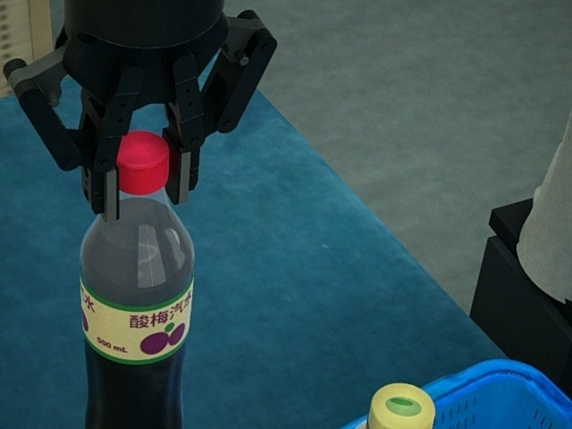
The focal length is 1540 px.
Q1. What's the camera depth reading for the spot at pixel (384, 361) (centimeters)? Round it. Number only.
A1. 129

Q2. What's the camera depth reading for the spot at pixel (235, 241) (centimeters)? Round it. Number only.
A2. 138

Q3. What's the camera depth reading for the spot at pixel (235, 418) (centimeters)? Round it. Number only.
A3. 123

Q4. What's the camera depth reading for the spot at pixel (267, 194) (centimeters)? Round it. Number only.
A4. 143

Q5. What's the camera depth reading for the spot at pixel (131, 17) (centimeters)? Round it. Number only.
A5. 68

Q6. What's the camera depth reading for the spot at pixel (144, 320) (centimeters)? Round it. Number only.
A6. 83

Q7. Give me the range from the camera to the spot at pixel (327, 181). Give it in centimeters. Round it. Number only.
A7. 145

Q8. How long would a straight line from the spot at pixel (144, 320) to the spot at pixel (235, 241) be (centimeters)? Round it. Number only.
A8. 56

